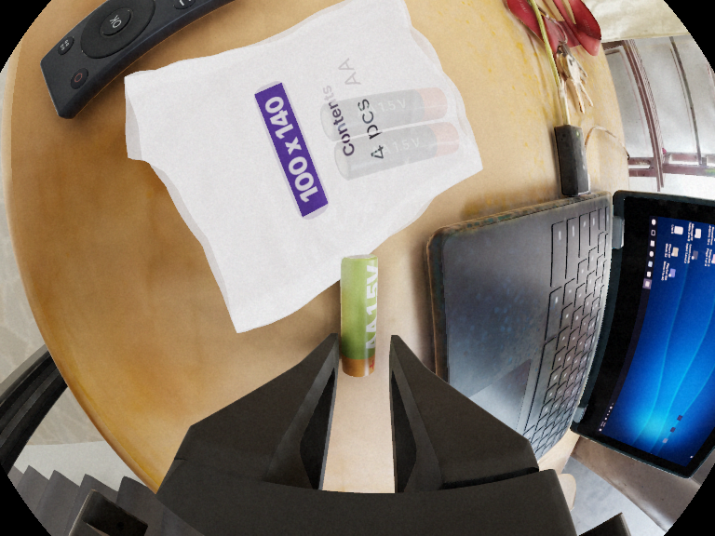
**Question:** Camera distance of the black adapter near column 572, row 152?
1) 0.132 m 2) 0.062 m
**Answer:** 1

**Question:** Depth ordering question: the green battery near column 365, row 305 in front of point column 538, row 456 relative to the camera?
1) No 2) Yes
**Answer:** 2

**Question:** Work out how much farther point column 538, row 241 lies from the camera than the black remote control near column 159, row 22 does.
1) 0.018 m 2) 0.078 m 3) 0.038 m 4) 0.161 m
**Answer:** 2

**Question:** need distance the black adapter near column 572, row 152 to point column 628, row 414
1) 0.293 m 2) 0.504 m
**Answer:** 1

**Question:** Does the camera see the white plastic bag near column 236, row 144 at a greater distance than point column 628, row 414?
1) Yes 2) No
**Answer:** 2

